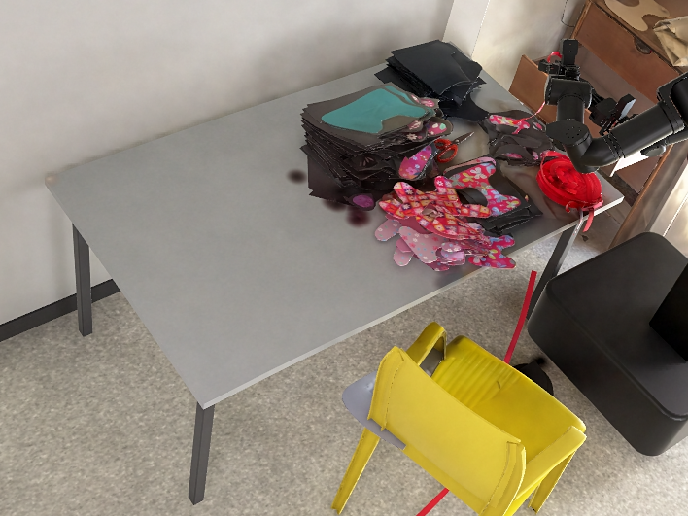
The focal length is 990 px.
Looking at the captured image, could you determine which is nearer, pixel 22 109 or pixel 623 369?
pixel 22 109

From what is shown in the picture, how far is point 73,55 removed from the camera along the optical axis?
2.522 m

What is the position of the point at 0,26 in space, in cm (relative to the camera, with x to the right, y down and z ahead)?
(-80.6, -54.3, 232.8)

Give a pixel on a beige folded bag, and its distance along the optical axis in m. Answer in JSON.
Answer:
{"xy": [687, 39], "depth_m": 3.307}

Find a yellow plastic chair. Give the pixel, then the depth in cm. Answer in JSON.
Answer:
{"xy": [496, 465], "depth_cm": 234.0}

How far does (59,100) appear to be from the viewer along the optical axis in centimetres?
259.7

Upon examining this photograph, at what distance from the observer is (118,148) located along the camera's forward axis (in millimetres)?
2857

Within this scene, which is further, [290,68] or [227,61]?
[290,68]

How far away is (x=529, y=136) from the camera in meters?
3.165

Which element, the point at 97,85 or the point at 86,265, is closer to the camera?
the point at 97,85

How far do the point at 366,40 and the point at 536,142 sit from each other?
64.1cm

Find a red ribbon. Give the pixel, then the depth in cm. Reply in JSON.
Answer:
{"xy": [551, 176], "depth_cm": 302.9}

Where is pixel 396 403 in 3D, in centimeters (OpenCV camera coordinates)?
(13.3, 36.7, 249.8)

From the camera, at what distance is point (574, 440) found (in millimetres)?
2579

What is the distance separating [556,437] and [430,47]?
1314 mm

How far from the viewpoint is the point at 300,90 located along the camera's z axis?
3196mm

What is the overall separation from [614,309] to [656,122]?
2.795 feet

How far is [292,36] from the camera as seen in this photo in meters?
2.990

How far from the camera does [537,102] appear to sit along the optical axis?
353.2 cm

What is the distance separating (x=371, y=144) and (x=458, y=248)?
381 mm
